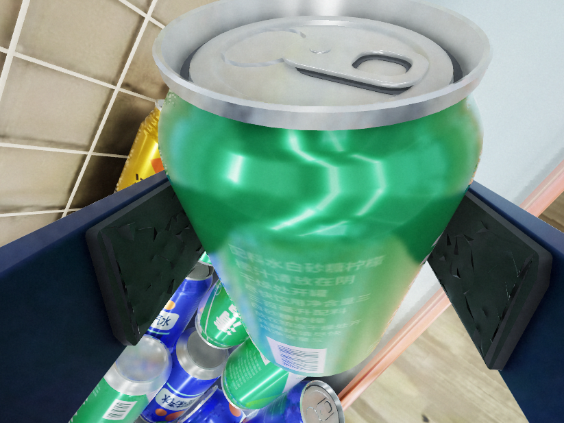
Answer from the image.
### Report the point-to-point distance between the green can at x=264, y=130 and the point at x=151, y=35. Give it in mm.
The segment joining the green can at x=264, y=130 and the point at x=151, y=35 has a length of 271 mm.

### Say how far the point at x=156, y=411 is from the point at x=256, y=55. Give it in mm.
Taking depth into account, the point at x=156, y=411 and the point at x=256, y=55 are 395 mm apart.

### The green can at x=264, y=130 and the point at x=336, y=334: which one is nearer to the camera?
In the comparison between the green can at x=264, y=130 and the point at x=336, y=334, the closer to the camera is the green can at x=264, y=130.

### I need to know which of the point at x=256, y=55 and the point at x=6, y=206 is farther from the camera.
Between the point at x=6, y=206 and the point at x=256, y=55, the one that lies farther from the camera is the point at x=6, y=206.

### Depth reading at the point at x=384, y=6? Give it in mm.
The depth of the point at x=384, y=6 is 63 mm.

### Is the point at x=49, y=264 at a shallower depth than the point at x=156, y=411? Return a boolean.
true

### Report the depth value at the point at x=151, y=35. Give it in mm.
By my estimate, the point at x=151, y=35 is 249 mm from the camera.

